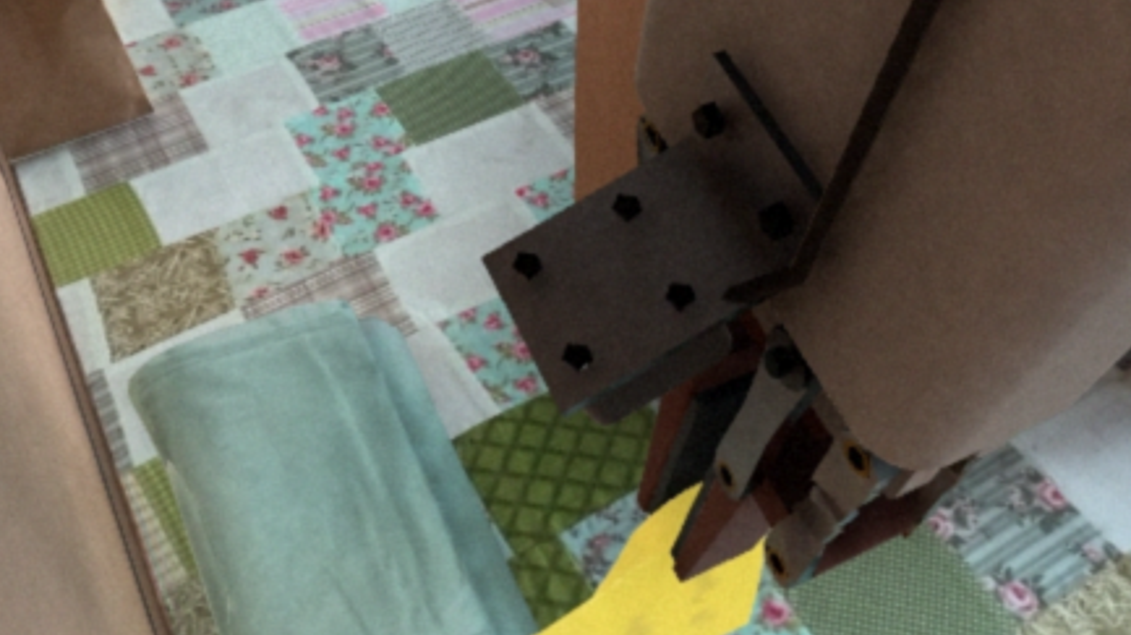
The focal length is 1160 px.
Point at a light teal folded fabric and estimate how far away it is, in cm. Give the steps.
Location: (369, 482)
Endpoints: (201, 578), (474, 491)
Size in pixels = √((474 − 201)² + (578 − 491)²) = 287 px
Physical size ≈ 13.5 cm
Distance = focal length × physical size ÷ size in pixels = 1160 × 13.5 ÷ 287 = 54.6 cm
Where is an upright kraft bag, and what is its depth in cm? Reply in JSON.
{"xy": [74, 79], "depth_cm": 83.1}
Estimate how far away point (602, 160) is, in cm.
60.8
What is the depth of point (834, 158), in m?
0.140
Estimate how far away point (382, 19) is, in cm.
95.2
